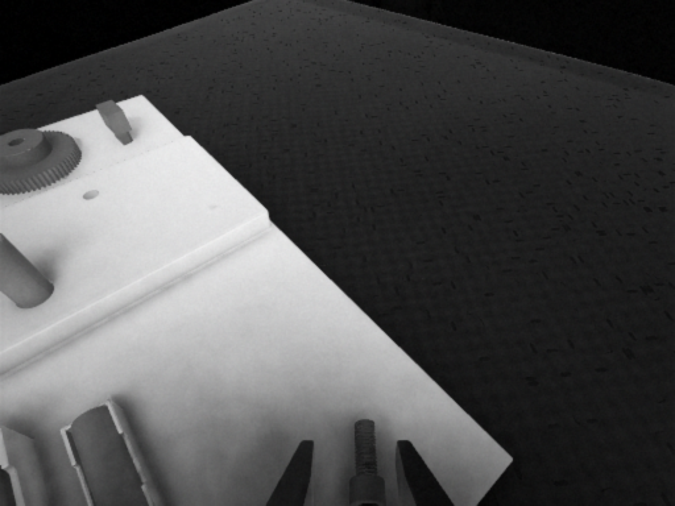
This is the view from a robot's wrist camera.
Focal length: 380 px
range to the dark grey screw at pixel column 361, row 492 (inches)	5
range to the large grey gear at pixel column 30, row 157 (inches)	10
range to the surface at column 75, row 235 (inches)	8
